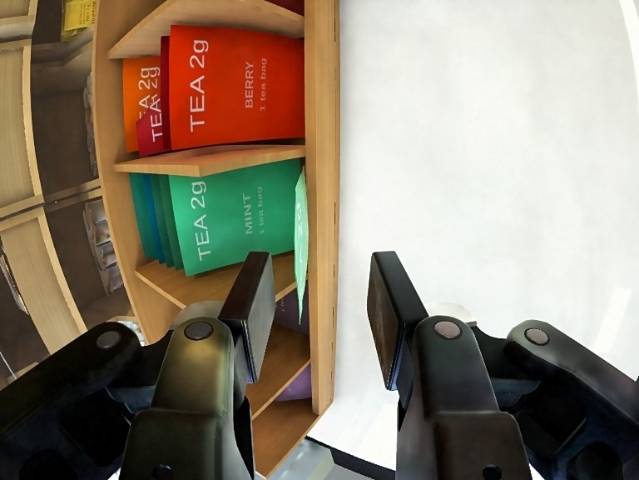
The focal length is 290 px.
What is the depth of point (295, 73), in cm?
14.0
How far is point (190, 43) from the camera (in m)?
0.10
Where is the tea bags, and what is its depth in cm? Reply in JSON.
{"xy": [201, 107], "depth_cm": 11.7}
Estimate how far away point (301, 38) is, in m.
0.14
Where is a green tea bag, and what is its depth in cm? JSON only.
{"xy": [300, 207], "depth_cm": 11.8}
